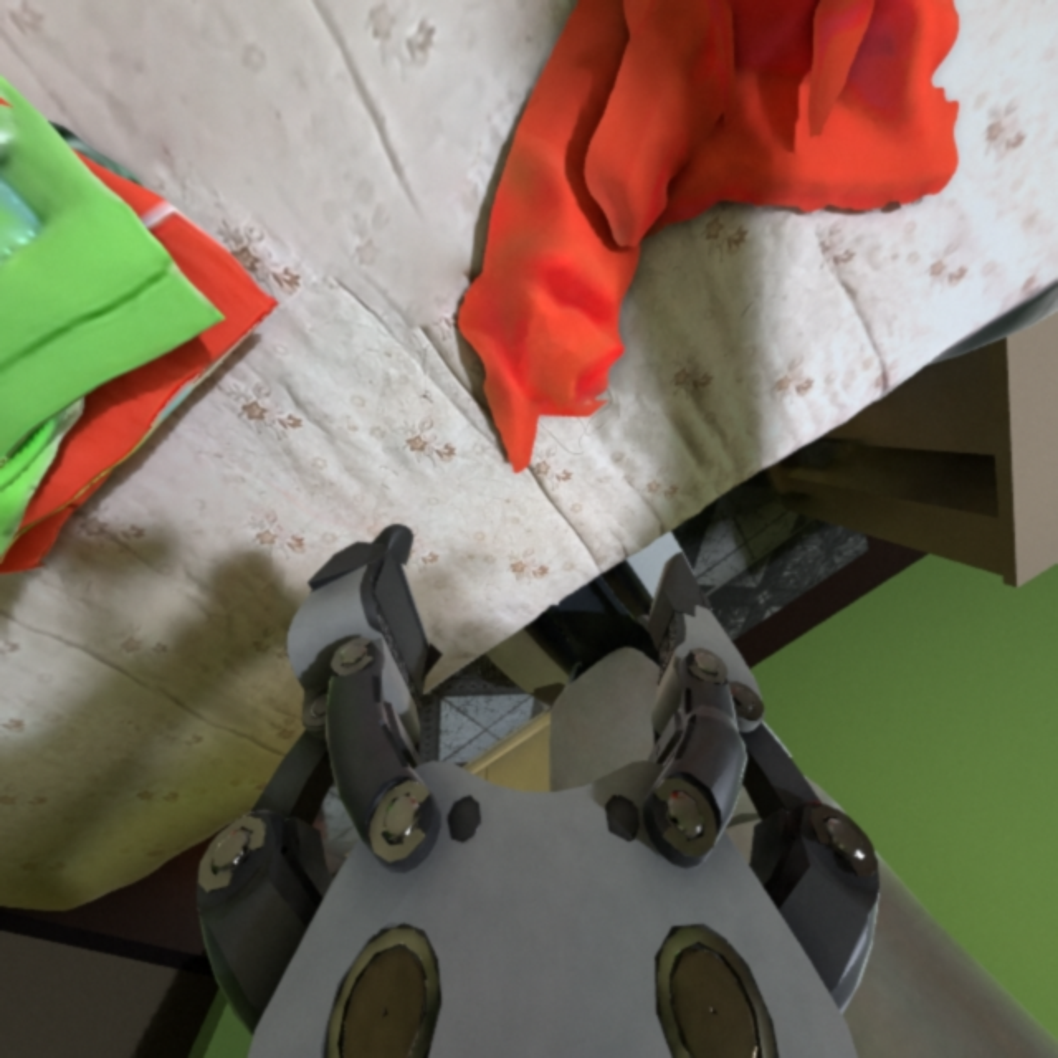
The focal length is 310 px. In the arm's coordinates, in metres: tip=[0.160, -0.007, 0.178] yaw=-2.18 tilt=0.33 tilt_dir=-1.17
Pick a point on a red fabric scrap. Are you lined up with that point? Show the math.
Red fabric scrap: pixel (624, 162)
Where the gripper would land: (500, 477)
Gap right in the picture ~ 0.083 m
Gap up in the picture ~ 0.202 m
Picture right, in the arm's axes = (cos(yaw), sin(yaw)) = (cos(-2.18), sin(-2.18)) = (-0.572, -0.820)
Picture up, in the arm's axes = (-sin(yaw), cos(yaw)) = (0.820, -0.572)
Move = gap right * picture right + gap up * picture up = 0.083 * (-0.572, -0.820) + 0.202 * (0.820, -0.572) = (0.118, -0.184) m
Goal = tip + move = (0.160, -0.007) + (0.118, -0.184) = (0.278, -0.191) m
Length of the move = sqrt(0.118**2 + (-0.184)**2) = 0.219 m
Lined up (within 0.02 m)? 0.219 >= 0.02, so no
